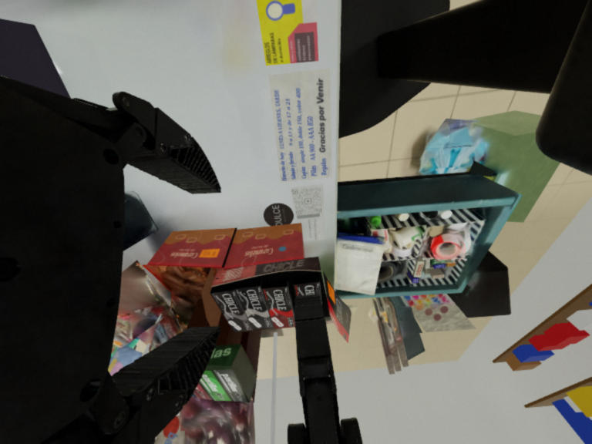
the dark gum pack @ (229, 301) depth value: 26 cm.
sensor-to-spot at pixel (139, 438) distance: 8 cm.
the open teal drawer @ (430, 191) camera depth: 39 cm.
